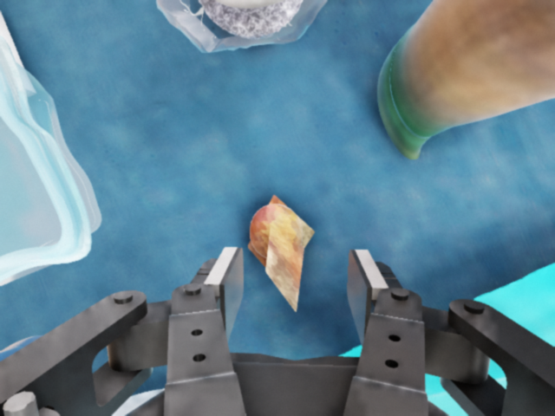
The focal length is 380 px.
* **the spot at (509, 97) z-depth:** 13.6 centimetres
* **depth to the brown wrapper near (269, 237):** 19.9 centimetres
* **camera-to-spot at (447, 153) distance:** 21.7 centimetres
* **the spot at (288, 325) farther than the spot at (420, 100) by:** 5.4 centimetres
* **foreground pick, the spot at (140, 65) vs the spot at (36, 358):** The spot at (36, 358)
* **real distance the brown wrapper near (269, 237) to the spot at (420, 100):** 9.7 centimetres
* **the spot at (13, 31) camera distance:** 22.7 centimetres
